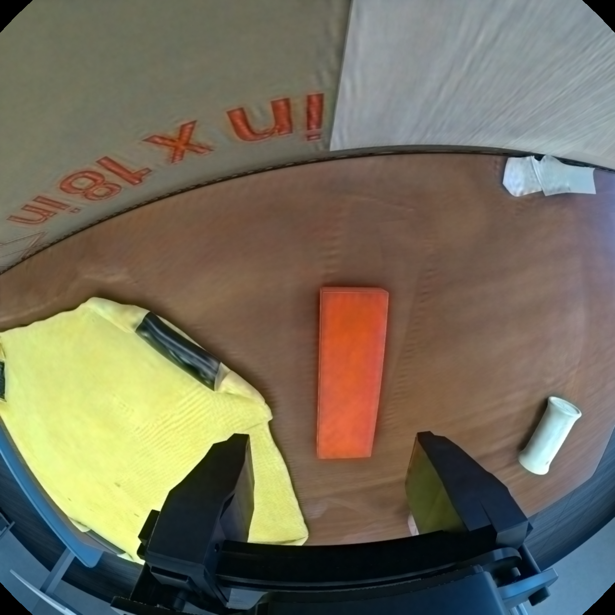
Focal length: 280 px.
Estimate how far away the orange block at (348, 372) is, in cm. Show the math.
Actual size ≈ 2.9 cm
Edges: (318, 372), (381, 373)
Size in pixels = √((381 − 318)² + (373 − 372)²) = 63 px
Depth = focal length × actual size / size in pixels = 280 × 2.9 / 63 = 12.9 cm
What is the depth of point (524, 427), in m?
0.149
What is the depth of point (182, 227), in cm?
12.2
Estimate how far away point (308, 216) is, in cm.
12.1
